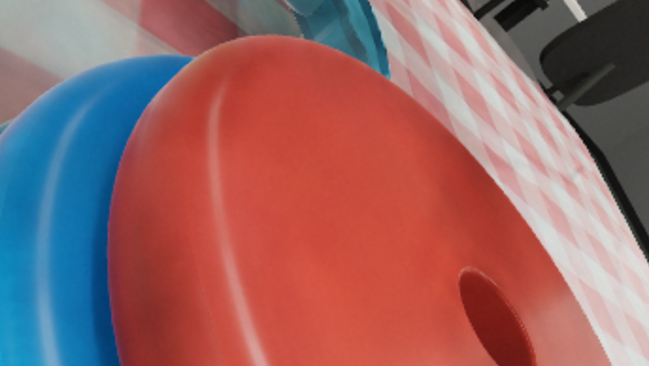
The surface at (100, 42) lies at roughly 0.148 meters from the camera.
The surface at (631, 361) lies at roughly 0.316 meters from the camera.
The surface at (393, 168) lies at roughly 0.092 meters from the camera.
